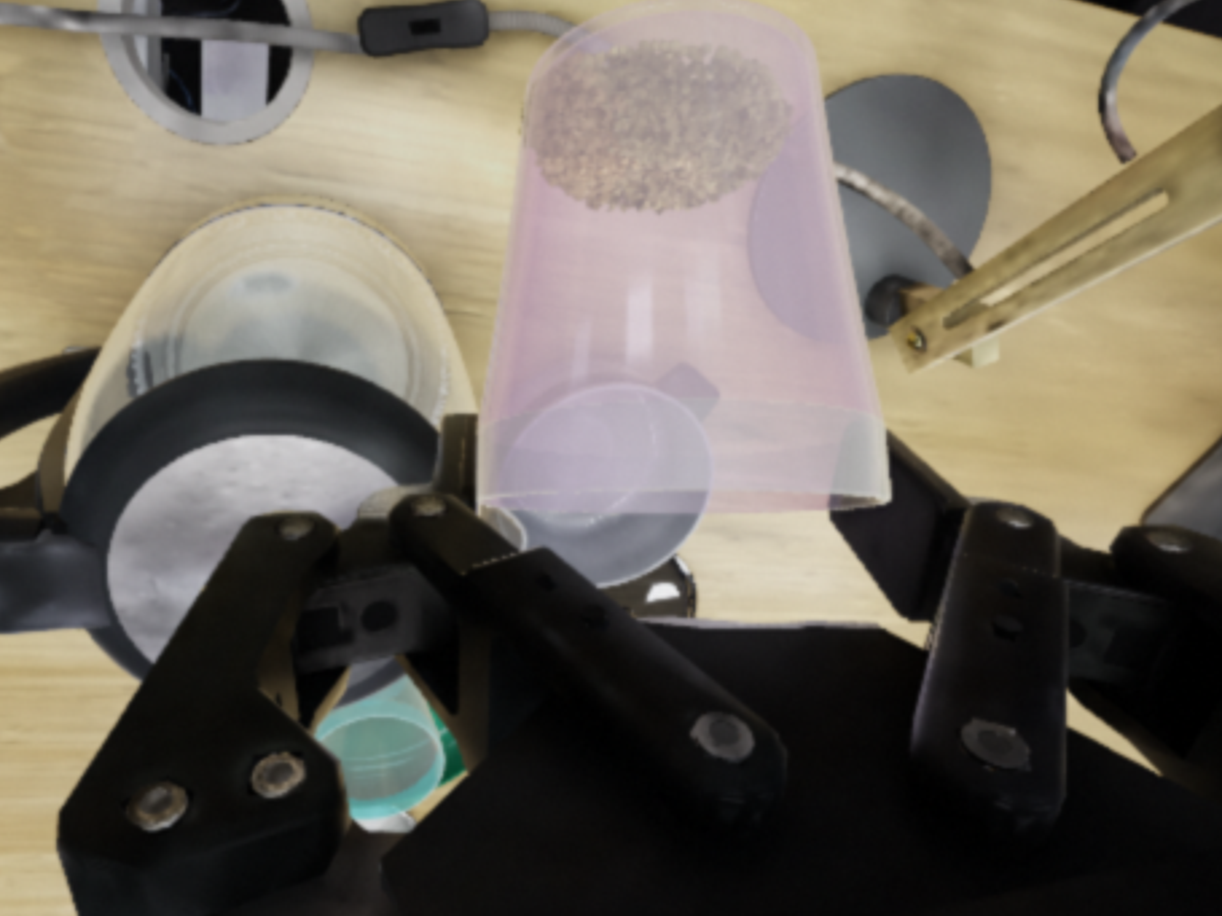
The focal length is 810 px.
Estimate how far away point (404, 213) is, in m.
0.421
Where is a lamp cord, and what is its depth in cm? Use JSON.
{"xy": [433, 28], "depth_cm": 37.2}
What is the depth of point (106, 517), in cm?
21.7
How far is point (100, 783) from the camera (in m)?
0.072
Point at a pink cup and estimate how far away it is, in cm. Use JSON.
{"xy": [627, 372], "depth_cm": 12.1}
